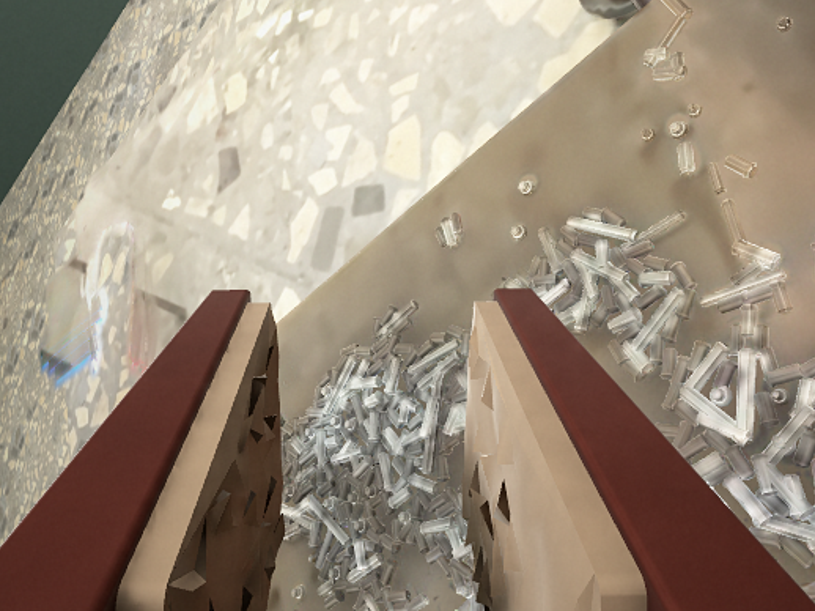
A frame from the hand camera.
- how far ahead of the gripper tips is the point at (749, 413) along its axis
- 70 mm
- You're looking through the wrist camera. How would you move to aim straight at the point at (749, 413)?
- right: 75 mm, then down: 36 mm
